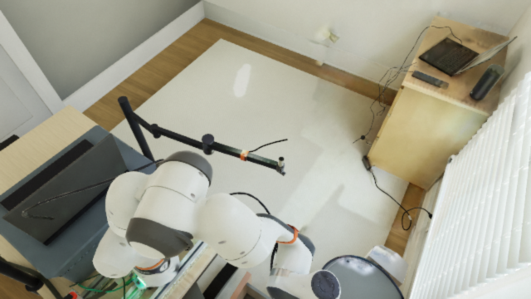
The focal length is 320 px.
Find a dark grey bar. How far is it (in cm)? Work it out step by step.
Position in the image: (428, 79)
Edges: (413, 73), (447, 86)
Apparent span = √((447 − 413)² + (86 − 73)²) = 36 px
Real span ≈ 19.1 cm
Distance = focal length × real span / apparent span = 320 × 19.1 / 36 = 169.8 cm
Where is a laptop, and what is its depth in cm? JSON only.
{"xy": [446, 57], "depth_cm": 187.4}
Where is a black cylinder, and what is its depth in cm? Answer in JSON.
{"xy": [483, 90], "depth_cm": 163.0}
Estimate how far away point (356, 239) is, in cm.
201.5
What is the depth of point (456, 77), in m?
1.794
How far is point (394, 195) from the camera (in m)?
2.209
